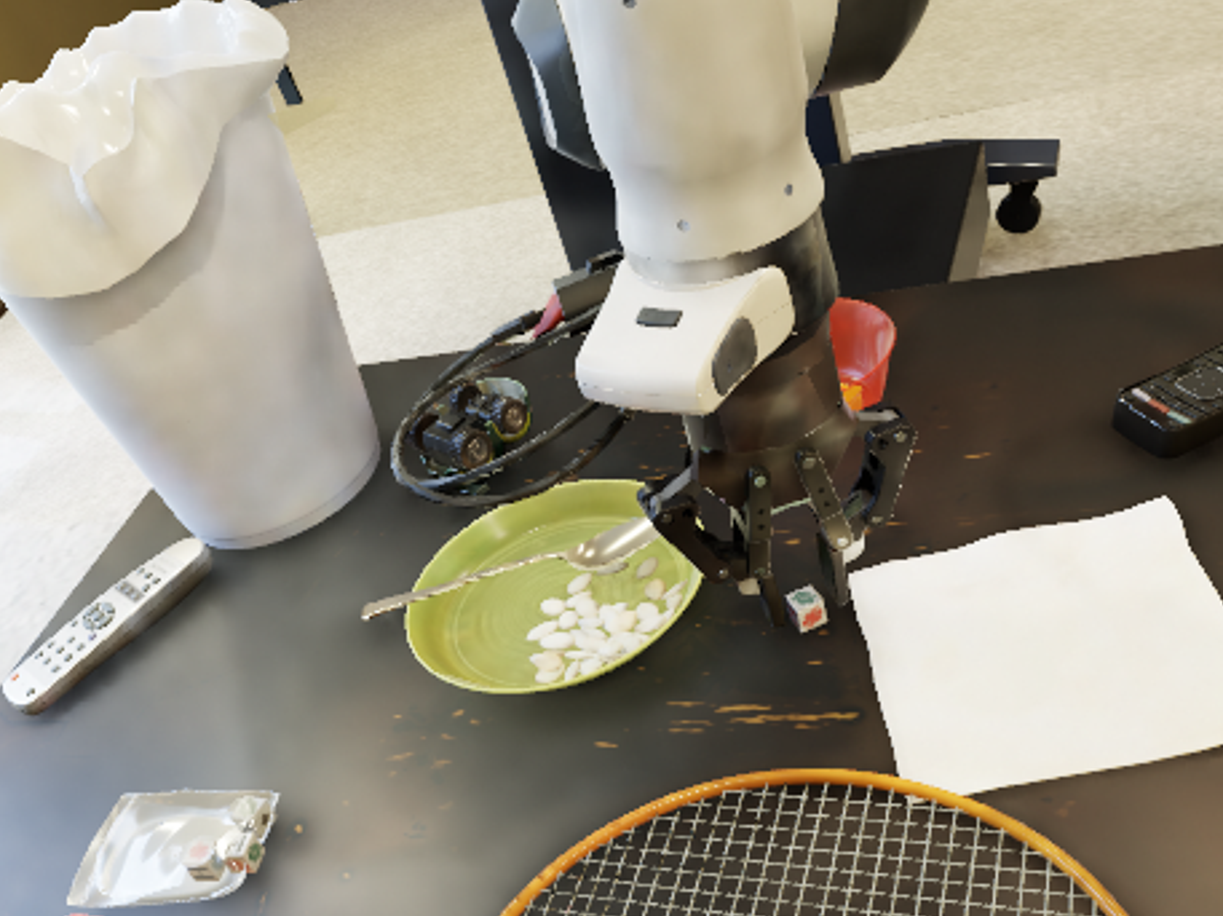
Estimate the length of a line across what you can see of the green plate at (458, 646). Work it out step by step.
Real size: about 16.7 cm
Edge pixels: (417, 657), (698, 587)
Apparent size = sqrt((698 - 417)^2 + (657 - 587)^2) = 290 px
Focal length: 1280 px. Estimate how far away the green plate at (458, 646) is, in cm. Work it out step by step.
Depth = focal length * real size / apparent size = 1280 * 16.7 / 290 = 73.7 cm
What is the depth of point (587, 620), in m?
0.739
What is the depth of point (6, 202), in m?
0.719
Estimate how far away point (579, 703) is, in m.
0.699
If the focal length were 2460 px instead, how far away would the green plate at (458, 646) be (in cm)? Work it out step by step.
Depth = focal length * real size / apparent size = 2460 * 16.7 / 290 = 141.7 cm
